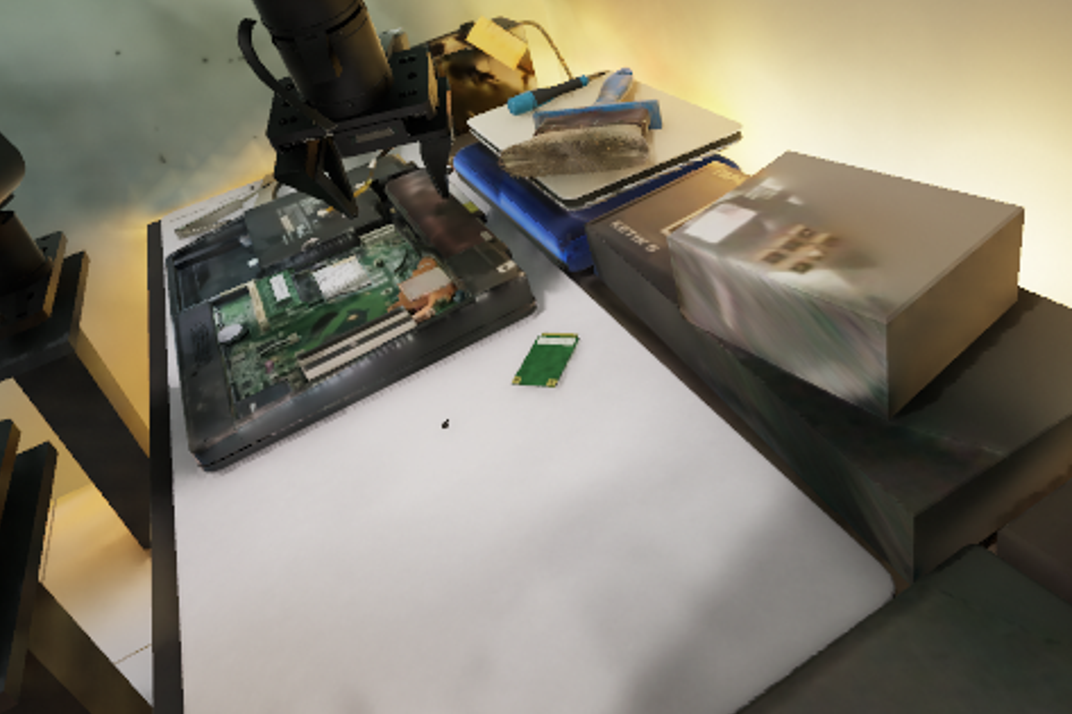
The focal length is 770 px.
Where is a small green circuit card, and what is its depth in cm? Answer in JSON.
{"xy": [551, 366], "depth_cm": 48.4}
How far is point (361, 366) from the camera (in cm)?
49.2
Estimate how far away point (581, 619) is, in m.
0.336
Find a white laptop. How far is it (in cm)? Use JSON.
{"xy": [683, 132], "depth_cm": 62.2}
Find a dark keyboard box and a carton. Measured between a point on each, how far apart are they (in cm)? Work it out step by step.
Dark keyboard box: pixel (1066, 372), depth ~ 34.0 cm
Carton: pixel (930, 273), depth ~ 33.2 cm
Gap across the image ~ 7.8 cm
Depth gap = 34.0 - 33.2 = 0.8 cm
Straight-line distance = sqrt(gap across the image**2 + depth gap**2) = sqrt(7.8**2 + 0.8**2) = 7.8 cm
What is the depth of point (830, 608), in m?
0.316
